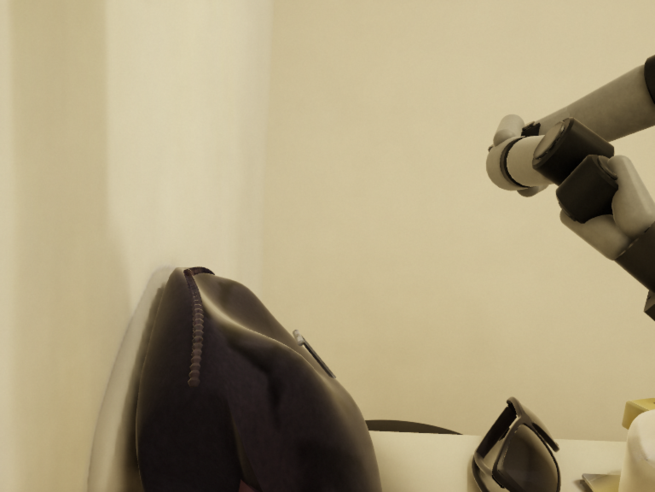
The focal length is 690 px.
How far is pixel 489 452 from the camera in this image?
514mm

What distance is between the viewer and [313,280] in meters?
2.141

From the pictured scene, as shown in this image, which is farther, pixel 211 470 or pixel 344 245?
pixel 344 245

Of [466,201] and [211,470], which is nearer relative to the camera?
[211,470]

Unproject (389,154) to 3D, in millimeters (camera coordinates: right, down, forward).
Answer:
(189, -280, 2105)

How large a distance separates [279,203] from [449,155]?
0.541 meters

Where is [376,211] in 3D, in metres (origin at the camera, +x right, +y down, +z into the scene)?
(0.151, -0.106, 2.124)

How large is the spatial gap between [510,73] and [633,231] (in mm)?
1590

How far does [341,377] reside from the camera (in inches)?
86.01

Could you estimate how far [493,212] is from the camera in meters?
2.144

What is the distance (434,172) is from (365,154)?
220mm

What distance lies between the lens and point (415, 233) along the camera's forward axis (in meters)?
2.140

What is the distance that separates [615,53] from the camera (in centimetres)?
210.3

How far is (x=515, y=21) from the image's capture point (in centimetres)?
207.5

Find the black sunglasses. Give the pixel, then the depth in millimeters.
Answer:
(522,446), 442 millimeters

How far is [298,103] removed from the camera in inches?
81.55

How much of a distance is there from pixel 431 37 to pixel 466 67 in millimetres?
140

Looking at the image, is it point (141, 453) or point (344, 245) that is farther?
point (344, 245)
